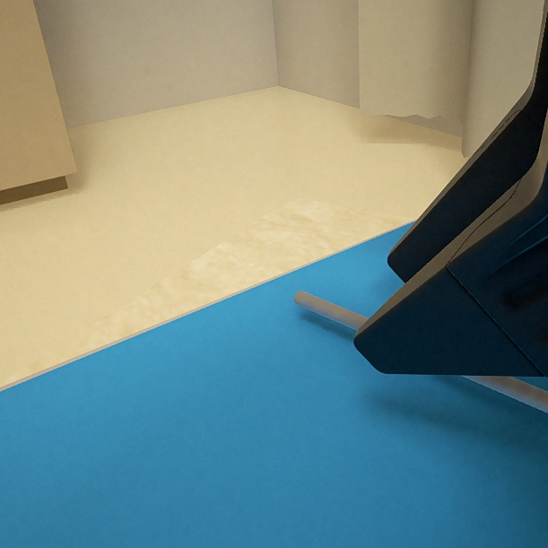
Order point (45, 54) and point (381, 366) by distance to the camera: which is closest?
Point (381, 366).
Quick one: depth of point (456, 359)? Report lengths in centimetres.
About 11.5 centimetres.
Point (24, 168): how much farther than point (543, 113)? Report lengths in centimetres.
About 91.8 centimetres.
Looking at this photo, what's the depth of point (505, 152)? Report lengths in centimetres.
About 14.1 centimetres.
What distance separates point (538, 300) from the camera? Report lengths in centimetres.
About 9.9 centimetres.
